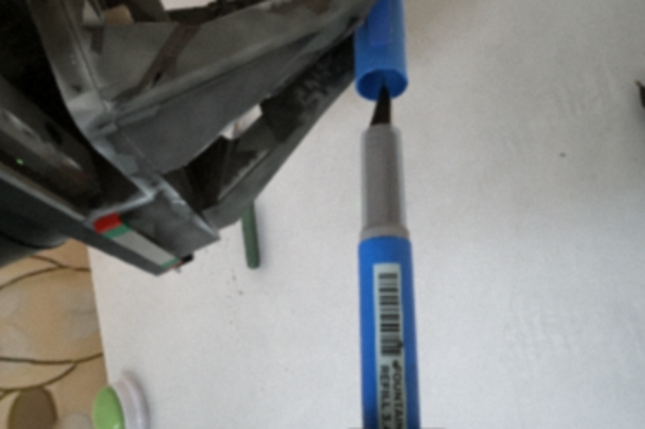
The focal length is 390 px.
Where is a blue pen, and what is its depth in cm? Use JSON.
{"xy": [391, 402], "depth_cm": 7.6}
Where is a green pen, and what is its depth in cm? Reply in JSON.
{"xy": [249, 232], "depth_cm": 30.3}
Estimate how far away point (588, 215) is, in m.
0.165
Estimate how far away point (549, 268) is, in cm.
17.6
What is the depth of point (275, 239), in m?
0.297
